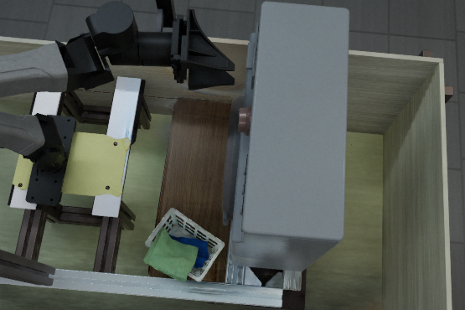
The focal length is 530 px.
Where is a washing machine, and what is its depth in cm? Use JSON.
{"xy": [312, 136], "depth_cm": 77.8}
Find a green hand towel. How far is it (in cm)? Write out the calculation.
Position in the image: (175, 255)
Opposite edges: (152, 243), (192, 266)
Size in the image = √((192 - 152)² + (266 - 243)²) = 46 px
True size ≈ 9.9 cm
Distance = focal length · true size / size in the image = 530 · 9.9 / 46 = 114.1 cm
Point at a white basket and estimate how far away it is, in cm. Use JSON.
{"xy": [177, 230], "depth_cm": 120.6}
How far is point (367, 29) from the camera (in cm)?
238.6
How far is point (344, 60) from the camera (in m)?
0.819
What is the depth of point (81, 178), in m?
1.138
